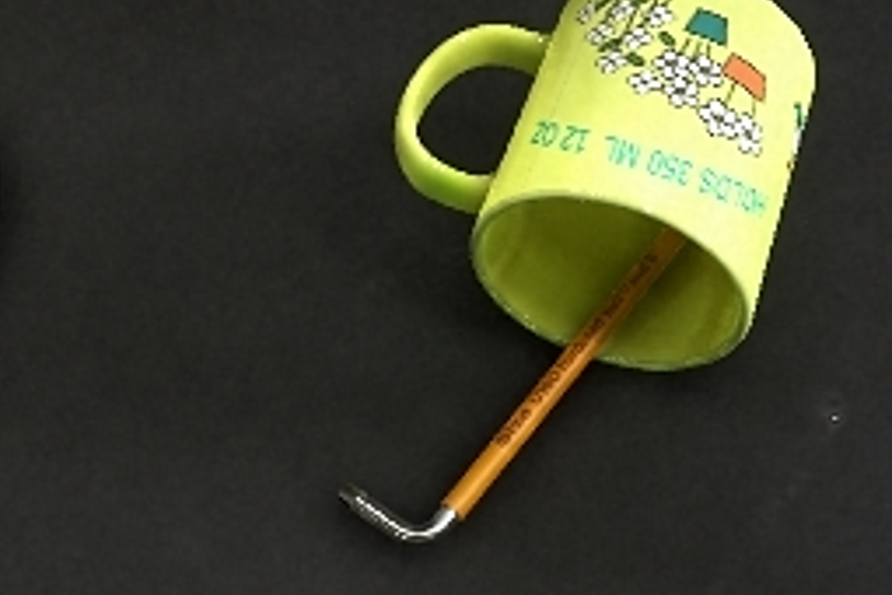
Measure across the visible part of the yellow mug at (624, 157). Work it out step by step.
Actual size ≈ 12.0 cm
Endpoints: (403, 98), (783, 200)
Size in pixels = √((783 − 403)² + (200 − 98)²) = 393 px
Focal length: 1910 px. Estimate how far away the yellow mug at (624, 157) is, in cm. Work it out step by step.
Depth = focal length × actual size ÷ size in pixels = 1910 × 12.0 ÷ 393 = 58.3 cm
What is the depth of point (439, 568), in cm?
56.1
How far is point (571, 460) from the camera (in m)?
0.58
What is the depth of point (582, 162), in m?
0.54
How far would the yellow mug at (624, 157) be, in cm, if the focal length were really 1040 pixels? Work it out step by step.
Depth = focal length × actual size ÷ size in pixels = 1040 × 12.0 ÷ 393 = 31.8 cm
